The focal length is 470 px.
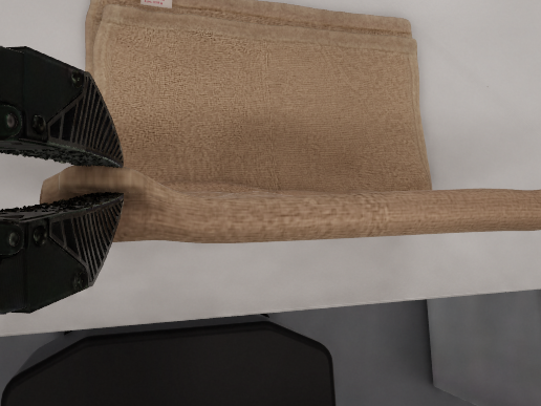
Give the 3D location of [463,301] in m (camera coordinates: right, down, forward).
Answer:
(0.505, 0.257, 1.235)

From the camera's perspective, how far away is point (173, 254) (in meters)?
0.42

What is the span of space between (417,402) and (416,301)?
282 mm

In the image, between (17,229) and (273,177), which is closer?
(17,229)

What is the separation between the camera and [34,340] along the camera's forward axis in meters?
1.08

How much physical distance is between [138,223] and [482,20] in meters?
0.51

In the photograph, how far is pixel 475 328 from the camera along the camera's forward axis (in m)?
1.20

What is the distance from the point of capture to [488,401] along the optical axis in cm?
116.3

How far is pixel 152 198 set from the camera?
0.672ft

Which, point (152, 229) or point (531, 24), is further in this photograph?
point (531, 24)

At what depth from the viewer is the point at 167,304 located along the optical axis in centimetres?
41.8

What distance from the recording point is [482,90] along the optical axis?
0.54m

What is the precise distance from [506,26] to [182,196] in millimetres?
517

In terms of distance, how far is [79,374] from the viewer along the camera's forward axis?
824 millimetres

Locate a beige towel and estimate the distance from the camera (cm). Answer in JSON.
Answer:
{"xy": [193, 67], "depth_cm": 42.9}

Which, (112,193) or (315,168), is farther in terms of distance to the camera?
(315,168)

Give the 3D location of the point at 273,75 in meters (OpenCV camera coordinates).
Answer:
(0.002, -0.125, 0.456)

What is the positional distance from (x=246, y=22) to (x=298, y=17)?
0.06 meters
